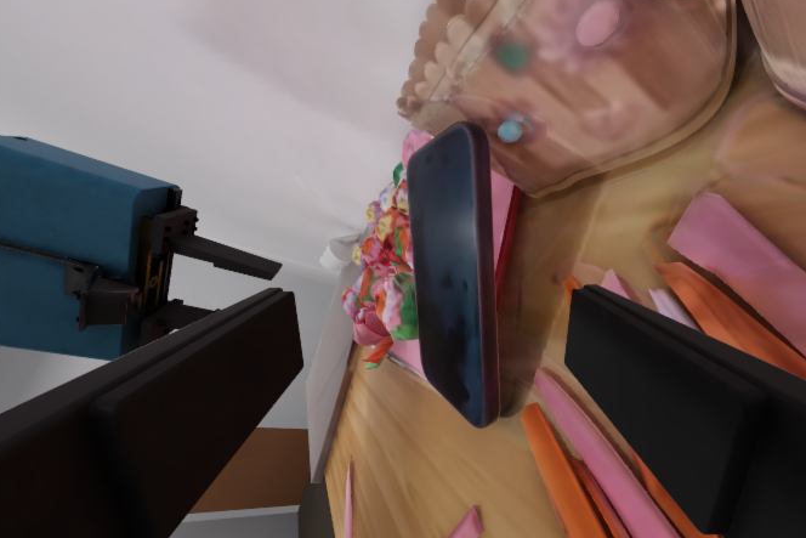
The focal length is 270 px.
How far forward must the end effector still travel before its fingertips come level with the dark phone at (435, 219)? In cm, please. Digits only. 8.4
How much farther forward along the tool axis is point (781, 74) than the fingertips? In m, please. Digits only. 0.022
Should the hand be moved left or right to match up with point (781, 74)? right
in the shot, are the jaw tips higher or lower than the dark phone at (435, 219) Lower
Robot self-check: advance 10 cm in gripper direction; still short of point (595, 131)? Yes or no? No
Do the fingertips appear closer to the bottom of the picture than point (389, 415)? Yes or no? No
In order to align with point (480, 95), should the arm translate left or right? right
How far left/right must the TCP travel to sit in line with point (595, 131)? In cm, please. right: 6.7
